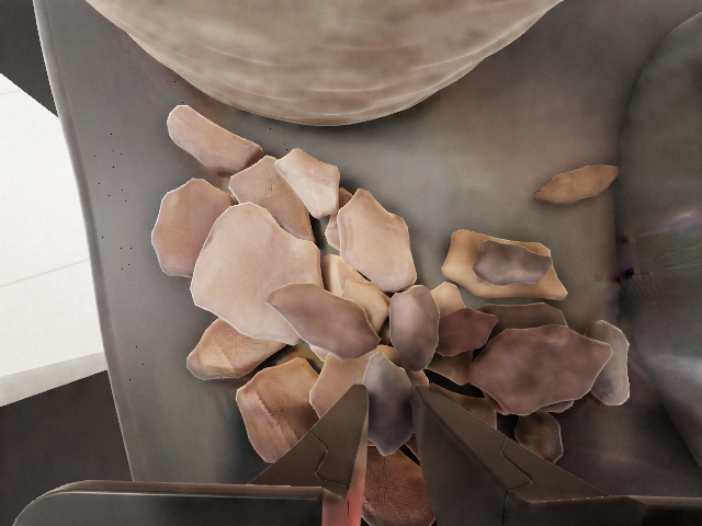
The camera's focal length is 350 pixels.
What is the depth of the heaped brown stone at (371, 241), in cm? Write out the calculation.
Real span ~ 3.7 cm
Endpoints: (339, 210), (413, 280)
Span in the image = sqrt((413 - 339)**2 + (280 - 210)**2) = 102 px
Depth = focal length * real span / span in the image = 350 * 3.7 / 102 = 12.7 cm
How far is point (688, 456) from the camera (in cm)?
16.6
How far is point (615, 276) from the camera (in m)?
0.171
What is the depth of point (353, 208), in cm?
12.6
